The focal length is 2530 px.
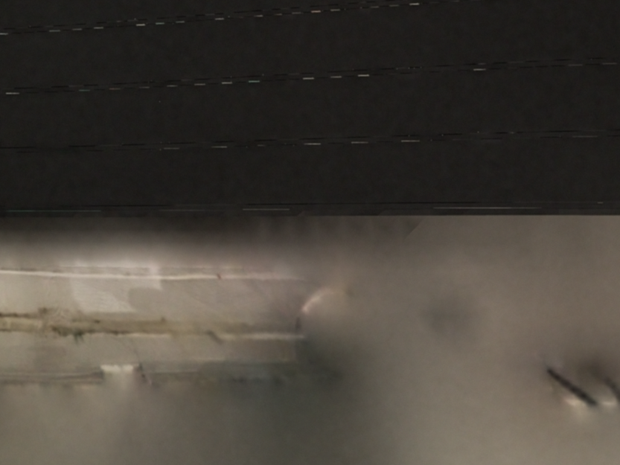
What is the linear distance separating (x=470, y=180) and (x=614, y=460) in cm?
43.6

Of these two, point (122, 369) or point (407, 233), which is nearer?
point (407, 233)

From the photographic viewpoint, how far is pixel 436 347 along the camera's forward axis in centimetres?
361.6

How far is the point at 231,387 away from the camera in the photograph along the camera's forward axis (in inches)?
150.92

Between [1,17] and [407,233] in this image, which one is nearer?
[407,233]

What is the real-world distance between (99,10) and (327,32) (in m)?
0.40

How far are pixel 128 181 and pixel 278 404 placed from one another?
414mm

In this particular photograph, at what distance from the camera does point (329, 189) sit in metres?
3.68

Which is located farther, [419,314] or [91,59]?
[91,59]

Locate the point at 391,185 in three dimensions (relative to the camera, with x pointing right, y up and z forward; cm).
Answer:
(11.6, 6.7, 361.8)

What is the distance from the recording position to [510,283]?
3525mm

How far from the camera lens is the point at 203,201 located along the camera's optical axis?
3.80 meters

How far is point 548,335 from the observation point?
11.495ft

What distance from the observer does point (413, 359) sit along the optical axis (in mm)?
3642

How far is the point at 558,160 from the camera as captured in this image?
3450mm

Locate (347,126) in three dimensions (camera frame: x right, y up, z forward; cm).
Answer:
(5.3, 15.3, 364.1)

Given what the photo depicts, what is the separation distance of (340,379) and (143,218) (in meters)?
0.41

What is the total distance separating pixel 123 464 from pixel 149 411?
0.11 m

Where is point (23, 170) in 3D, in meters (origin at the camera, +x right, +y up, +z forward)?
(-0.450, 0.097, 3.975)

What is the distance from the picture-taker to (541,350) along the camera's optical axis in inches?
138.37
